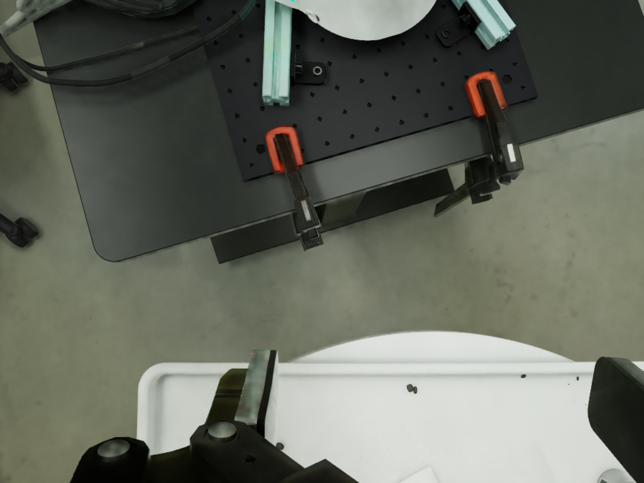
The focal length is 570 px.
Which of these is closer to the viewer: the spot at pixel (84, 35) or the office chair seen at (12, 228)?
It's the spot at pixel (84, 35).
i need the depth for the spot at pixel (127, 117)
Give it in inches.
The camera is 21.9 inches from the spot at pixel (127, 117).
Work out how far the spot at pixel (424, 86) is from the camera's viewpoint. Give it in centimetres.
55.8 centimetres, roughly.
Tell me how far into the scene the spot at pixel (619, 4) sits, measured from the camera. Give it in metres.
Looks like 0.581 metres.
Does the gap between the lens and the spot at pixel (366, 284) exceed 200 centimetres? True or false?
False.
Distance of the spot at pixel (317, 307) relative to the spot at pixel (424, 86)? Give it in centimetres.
My estimate is 94.1 centimetres.
